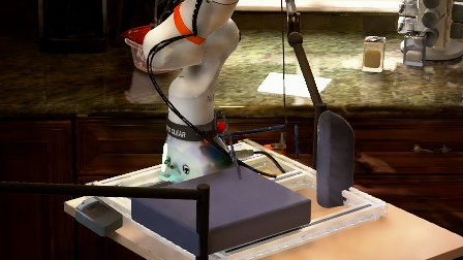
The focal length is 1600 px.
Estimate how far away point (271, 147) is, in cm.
412.6
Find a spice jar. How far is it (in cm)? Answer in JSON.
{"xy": [376, 54], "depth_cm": 440.5}
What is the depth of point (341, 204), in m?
3.84
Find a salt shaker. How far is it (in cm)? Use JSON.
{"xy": [413, 44], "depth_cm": 445.9}
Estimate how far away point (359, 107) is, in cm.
418.3
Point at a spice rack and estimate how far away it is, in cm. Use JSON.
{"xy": [435, 17], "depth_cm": 446.8}
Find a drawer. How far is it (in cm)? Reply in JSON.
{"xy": [424, 148], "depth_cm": 426.3}
